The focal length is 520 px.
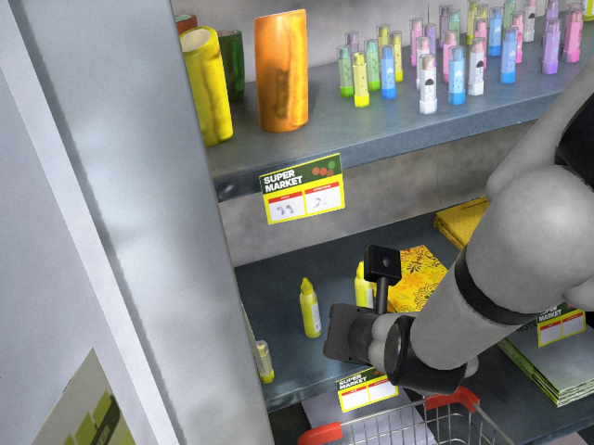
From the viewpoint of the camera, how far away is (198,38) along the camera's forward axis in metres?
0.684

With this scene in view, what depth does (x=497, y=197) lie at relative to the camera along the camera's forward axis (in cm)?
29.5

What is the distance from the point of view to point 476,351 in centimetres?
38.9

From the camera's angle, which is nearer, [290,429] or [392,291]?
[392,291]

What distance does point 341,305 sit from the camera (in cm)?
61.8

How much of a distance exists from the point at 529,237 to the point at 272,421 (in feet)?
3.599

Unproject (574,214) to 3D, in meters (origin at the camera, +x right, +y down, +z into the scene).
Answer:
(0.139, -0.004, 0.262)

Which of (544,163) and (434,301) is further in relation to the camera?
(434,301)

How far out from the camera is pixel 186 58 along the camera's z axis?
2.125ft

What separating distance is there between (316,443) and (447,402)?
0.243m

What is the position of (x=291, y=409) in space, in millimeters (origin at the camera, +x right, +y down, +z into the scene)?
(-12, 454, 1270)

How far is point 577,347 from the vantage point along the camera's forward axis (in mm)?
1256

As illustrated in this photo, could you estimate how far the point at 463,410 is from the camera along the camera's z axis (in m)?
1.205

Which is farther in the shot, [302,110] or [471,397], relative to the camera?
[471,397]

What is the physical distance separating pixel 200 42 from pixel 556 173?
20.85 inches

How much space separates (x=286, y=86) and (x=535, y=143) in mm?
438

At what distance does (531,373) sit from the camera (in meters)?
1.244
